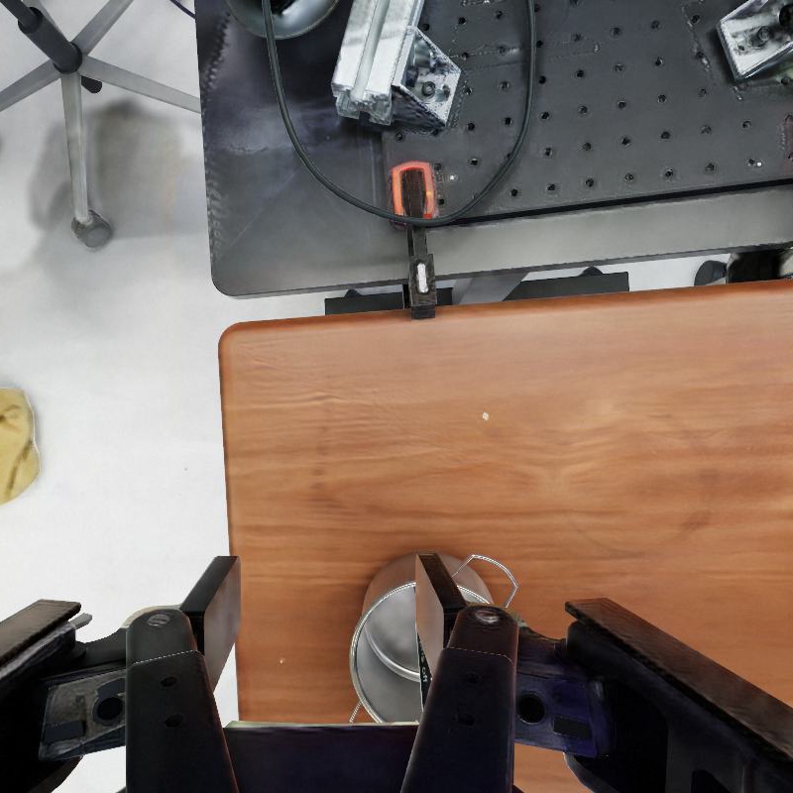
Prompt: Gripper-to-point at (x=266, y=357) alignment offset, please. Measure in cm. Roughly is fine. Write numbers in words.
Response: left by five centimetres, up by seven centimetres

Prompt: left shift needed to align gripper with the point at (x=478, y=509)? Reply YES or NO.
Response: NO

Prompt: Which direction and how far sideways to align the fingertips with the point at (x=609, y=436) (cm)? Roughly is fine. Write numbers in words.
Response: right by nineteen centimetres

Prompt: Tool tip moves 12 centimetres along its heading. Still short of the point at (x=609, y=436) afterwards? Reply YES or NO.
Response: YES

